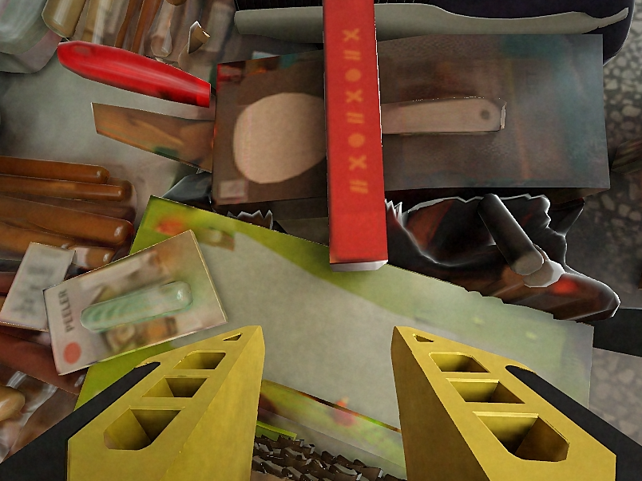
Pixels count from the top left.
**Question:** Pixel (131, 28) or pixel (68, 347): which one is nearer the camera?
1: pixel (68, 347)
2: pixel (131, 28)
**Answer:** 1

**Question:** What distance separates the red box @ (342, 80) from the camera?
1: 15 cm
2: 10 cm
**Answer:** 1

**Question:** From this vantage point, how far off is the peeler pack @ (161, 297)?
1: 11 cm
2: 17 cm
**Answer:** 2

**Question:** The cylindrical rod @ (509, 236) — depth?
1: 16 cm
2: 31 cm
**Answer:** 1

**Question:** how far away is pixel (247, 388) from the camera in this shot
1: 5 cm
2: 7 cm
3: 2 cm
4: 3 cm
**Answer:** 2

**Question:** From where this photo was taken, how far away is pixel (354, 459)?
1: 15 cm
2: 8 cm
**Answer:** 1

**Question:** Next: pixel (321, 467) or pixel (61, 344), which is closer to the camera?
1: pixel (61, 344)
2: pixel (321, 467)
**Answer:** 2

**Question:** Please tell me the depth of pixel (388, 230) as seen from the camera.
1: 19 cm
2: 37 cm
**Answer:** 1

